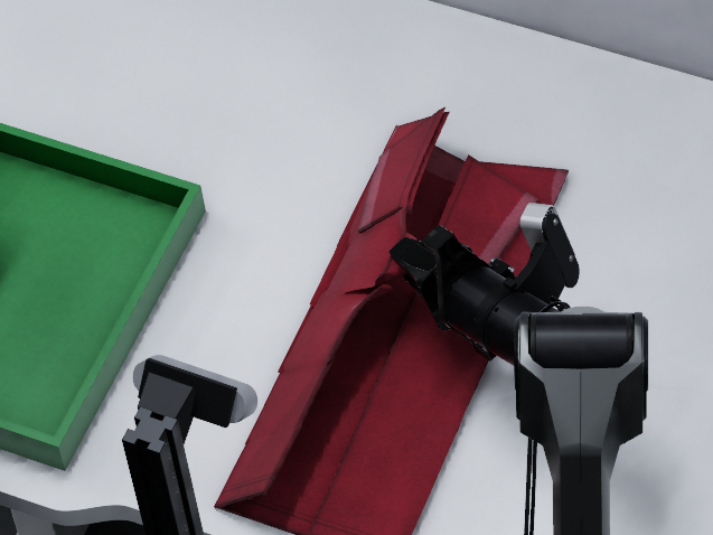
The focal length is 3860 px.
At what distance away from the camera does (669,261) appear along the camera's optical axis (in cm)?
329.9

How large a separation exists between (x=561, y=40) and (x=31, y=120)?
478 mm

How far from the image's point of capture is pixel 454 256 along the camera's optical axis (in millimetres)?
3138

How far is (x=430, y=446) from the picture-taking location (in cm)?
320.5

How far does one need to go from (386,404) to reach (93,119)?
0.413m

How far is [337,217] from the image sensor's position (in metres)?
3.353

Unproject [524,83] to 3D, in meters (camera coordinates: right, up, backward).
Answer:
(0.148, 0.163, -3.418)

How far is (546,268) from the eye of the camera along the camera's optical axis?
10.316 ft

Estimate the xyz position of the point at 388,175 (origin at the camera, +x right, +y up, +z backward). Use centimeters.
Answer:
(2.8, 7.9, -332.1)

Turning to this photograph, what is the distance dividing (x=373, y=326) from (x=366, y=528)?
198mm

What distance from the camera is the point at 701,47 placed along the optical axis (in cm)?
337.9

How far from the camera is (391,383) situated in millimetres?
3241

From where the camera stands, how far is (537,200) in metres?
3.330

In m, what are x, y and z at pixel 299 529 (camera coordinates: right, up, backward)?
(-0.047, -0.216, -3.174)

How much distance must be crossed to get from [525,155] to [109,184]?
0.366 m

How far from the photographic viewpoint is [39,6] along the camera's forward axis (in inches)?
138.31
